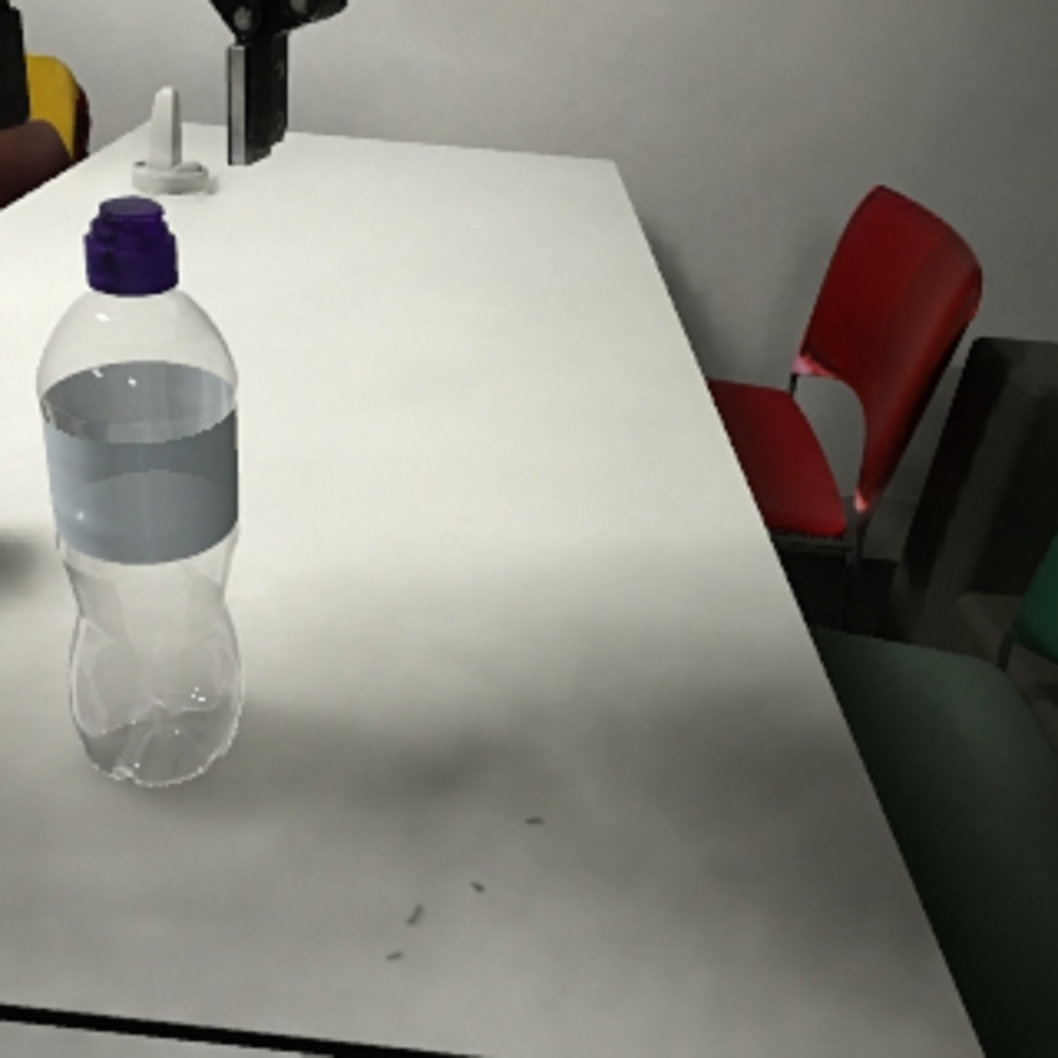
- farther one between the bottle at x=140, y=401 and the red chair at x=857, y=325: red chair
